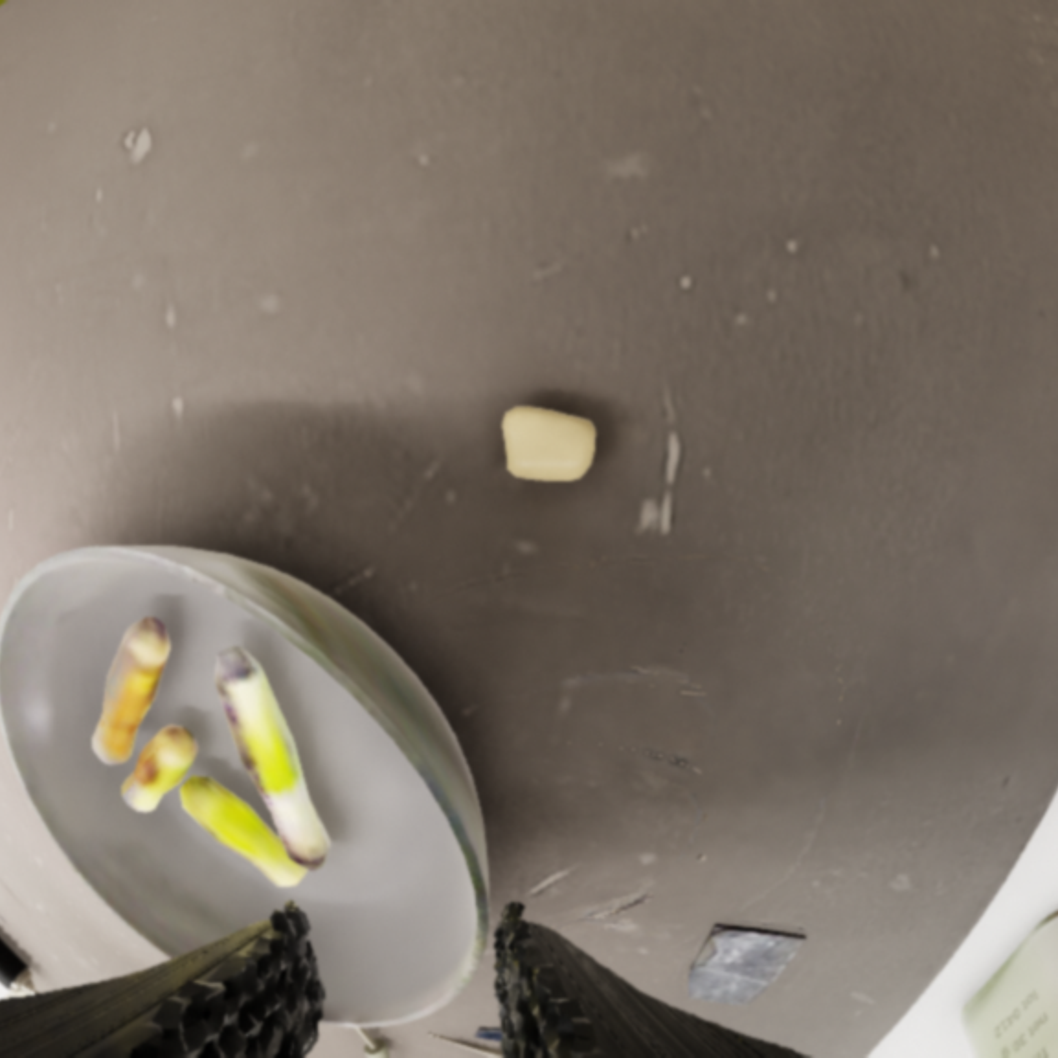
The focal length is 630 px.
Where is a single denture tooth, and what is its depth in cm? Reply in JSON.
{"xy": [557, 456], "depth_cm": 7.3}
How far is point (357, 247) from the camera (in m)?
0.079
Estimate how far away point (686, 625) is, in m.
0.079
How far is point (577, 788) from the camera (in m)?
0.090
